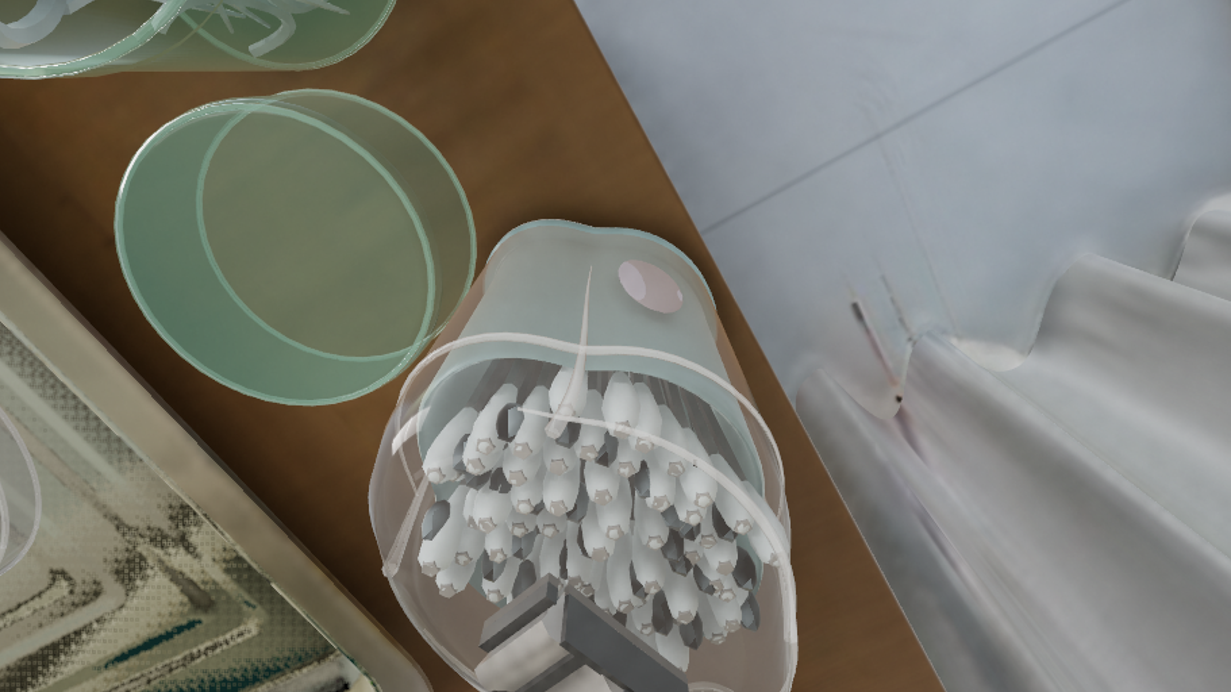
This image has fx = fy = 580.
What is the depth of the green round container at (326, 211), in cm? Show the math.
Real span: about 5.9 cm
Opposite edges: (277, 93), (316, 405)
Apparent span = sqrt((316 - 277)^2 + (405 - 93)^2) = 314 px
Depth = focal length * real span / apparent span = 580 * 5.9 / 314 = 10.9 cm
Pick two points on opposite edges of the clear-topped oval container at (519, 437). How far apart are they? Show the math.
Real span: about 4.6 cm
Opposite edges: (377, 544), (783, 469)
Apparent span = sqrt((783 - 377)^2 + (544 - 469)^2) = 413 px
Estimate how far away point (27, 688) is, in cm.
19.0
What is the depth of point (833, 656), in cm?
18.8
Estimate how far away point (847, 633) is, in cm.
18.5
